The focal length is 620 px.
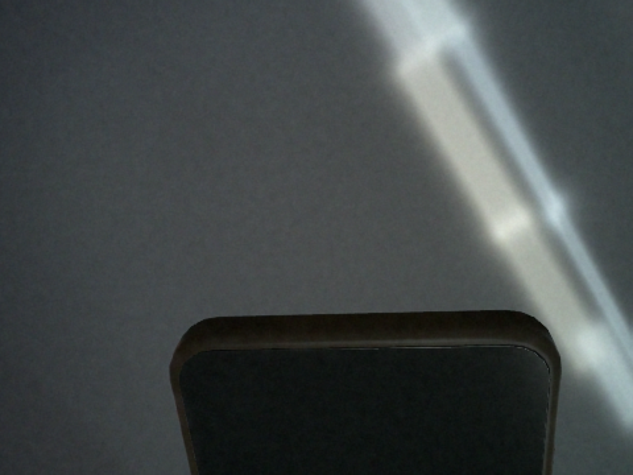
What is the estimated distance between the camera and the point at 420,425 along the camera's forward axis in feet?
0.404

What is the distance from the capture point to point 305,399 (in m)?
0.123

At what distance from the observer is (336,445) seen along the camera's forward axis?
0.127 m

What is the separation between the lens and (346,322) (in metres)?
0.121

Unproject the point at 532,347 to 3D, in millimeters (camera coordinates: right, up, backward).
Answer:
(40, -20, -114)

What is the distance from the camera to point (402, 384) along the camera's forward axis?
0.120 meters

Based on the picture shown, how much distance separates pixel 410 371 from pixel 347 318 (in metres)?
0.016

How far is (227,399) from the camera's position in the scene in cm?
12.5

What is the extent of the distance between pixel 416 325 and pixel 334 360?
0.017 metres

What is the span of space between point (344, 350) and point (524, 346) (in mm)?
33

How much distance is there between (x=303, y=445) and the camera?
128 millimetres

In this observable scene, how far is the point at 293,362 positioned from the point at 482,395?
0.037 metres

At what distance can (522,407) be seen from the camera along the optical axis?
119mm

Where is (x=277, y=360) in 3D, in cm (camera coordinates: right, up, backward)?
(-0.7, -2.4, -12.0)

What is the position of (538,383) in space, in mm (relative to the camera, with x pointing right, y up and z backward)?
(42, -28, -116)

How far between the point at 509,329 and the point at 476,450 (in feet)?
0.093

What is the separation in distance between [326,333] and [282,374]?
0.012 m

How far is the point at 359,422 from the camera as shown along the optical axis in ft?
0.408
